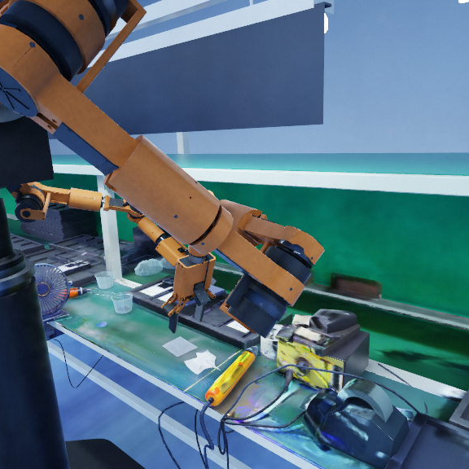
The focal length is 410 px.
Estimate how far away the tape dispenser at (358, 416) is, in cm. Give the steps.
True size ≈ 12.1 cm
Edges: (342, 451), (375, 383)
Size in pixels = √((375 − 342)² + (451 − 383)²) = 76 px
Depth = focal length × true size ÷ size in pixels = 410 × 12.1 ÷ 76 = 65.3 cm
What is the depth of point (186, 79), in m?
0.715
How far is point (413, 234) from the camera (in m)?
1.088
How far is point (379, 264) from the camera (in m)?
1.169
